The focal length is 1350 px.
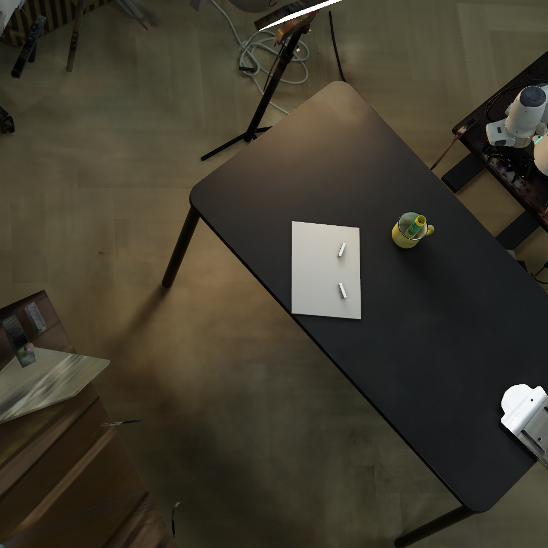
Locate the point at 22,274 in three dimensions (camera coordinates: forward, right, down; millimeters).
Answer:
(4618, -862, 3)

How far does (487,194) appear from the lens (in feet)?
16.944

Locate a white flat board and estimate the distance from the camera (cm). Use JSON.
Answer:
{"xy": [322, 292], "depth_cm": 403.5}

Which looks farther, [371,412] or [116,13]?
[116,13]

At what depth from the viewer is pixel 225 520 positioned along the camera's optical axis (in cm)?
447.4

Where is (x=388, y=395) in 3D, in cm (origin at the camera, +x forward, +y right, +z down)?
(397.0, 33.7, 35.8)

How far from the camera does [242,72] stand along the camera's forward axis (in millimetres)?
5107

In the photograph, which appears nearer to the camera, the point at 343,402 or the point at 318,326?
the point at 318,326

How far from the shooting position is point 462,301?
13.580 feet

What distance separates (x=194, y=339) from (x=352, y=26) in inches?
58.03

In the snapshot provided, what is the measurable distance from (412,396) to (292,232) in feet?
2.006

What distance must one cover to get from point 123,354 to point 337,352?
93.5 centimetres

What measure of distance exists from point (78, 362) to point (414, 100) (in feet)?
6.923

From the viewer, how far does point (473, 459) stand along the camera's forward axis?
395.9 centimetres

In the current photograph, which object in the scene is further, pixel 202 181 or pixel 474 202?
pixel 474 202

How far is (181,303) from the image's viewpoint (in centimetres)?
471.4

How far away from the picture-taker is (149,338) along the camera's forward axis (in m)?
4.641

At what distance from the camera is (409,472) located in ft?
15.368
